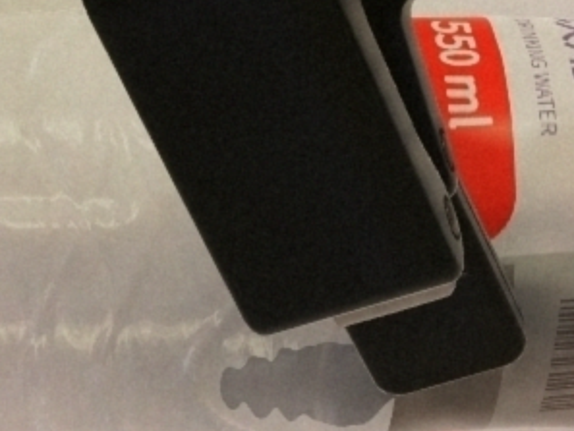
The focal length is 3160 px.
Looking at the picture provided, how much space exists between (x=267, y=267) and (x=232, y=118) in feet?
0.074

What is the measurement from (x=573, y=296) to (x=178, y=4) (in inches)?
5.26

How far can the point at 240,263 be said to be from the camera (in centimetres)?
37.5

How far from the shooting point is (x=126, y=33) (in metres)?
0.354

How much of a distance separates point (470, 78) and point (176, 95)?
122mm

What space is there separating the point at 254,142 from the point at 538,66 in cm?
12.1

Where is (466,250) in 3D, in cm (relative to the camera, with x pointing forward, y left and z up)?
(41.3, -2.3, -0.5)

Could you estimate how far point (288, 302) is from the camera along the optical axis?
14.92 inches

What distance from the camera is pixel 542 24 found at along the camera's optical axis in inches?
19.23

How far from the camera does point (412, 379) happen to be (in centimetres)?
43.1

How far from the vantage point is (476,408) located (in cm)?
47.9

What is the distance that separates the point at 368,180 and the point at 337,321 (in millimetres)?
40

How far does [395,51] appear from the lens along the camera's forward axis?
1.288 feet

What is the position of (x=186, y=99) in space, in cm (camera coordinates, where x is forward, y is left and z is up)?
(36.0, 1.1, 1.3)

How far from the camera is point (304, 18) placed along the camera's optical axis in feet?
1.157

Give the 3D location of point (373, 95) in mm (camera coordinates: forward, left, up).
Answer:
(360, -10, 14)

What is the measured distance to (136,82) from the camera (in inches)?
14.09
